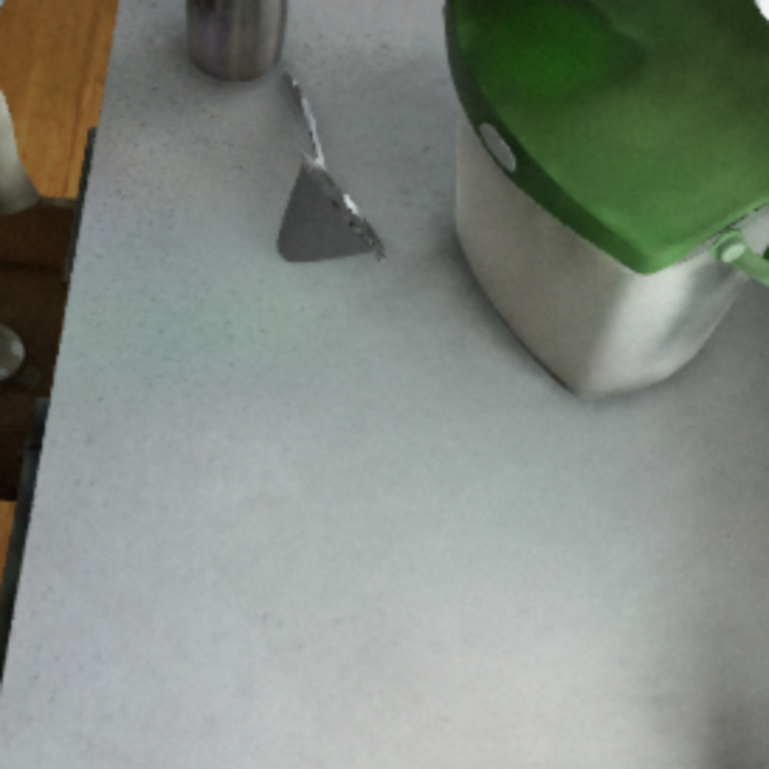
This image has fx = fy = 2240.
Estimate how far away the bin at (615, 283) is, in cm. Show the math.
True span ≈ 27.3 cm
Opposite edges: (467, 259), (761, 11)
Span in pixels = √((761 − 467)² + (259 − 11)²) = 385 px
Depth = focal length × true span / span in pixels = 2240 × 27.3 / 385 = 158.8 cm
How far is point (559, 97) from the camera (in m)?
1.502
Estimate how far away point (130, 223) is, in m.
1.720
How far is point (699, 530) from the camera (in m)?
1.564
